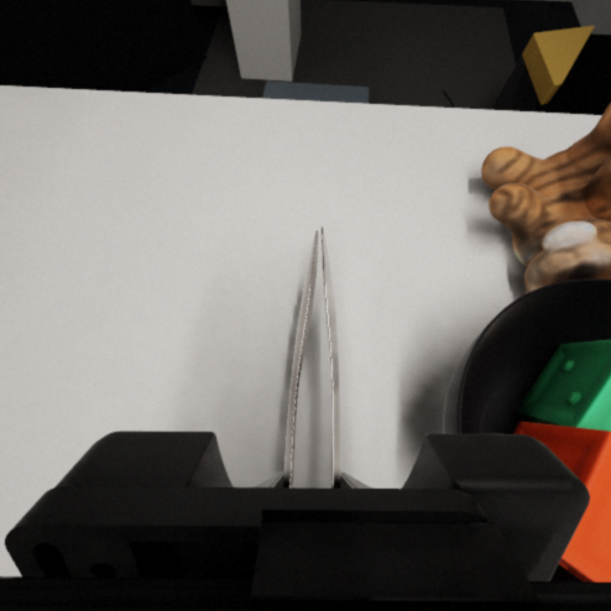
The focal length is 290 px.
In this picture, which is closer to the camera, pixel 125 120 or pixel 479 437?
pixel 479 437

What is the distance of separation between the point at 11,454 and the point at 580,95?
1.552m

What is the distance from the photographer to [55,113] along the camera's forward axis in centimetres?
31.4

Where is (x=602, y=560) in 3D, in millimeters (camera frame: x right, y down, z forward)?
(112, 97, 105)

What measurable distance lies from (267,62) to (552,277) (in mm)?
1720

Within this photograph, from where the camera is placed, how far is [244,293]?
0.753 ft

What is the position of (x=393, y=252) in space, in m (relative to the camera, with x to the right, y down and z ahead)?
(0.073, -0.042, 0.242)

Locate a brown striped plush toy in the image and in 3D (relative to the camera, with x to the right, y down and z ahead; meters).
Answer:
(578, 198), at (0.191, -0.074, 0.207)

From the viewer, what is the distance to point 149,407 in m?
0.197

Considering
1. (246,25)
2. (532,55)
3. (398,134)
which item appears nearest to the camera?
(398,134)

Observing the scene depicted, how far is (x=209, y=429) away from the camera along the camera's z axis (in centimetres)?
19.0

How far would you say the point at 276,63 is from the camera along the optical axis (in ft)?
4.748

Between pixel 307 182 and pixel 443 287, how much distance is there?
0.152 m

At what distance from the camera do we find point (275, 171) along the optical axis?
27.9 centimetres

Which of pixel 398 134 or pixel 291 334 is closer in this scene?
pixel 291 334

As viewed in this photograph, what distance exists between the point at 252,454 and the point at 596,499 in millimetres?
167

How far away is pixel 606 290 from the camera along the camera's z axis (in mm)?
159

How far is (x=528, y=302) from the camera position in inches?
6.34
